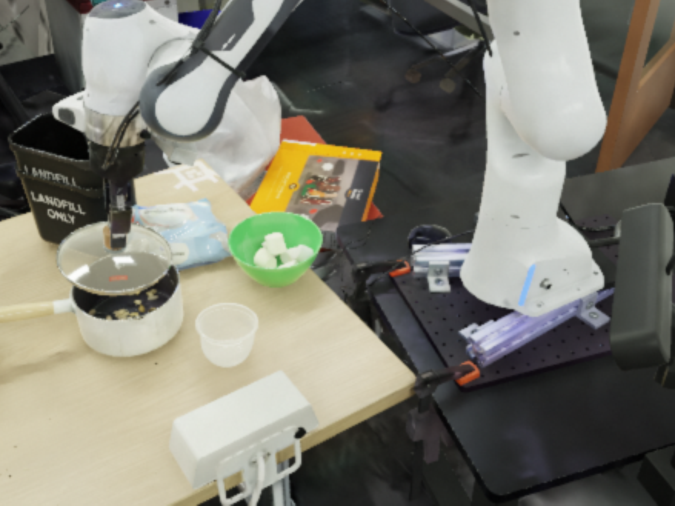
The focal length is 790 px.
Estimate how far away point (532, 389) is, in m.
1.16
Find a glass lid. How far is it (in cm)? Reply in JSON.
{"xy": [93, 271], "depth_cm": 112.5}
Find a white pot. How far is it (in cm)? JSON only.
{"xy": [116, 329], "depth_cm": 115.1}
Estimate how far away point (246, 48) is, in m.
0.89
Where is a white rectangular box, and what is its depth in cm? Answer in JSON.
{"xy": [249, 436], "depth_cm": 100.1}
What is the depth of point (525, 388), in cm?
116.3
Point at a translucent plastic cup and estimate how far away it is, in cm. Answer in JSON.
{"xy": [219, 329], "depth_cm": 120.3}
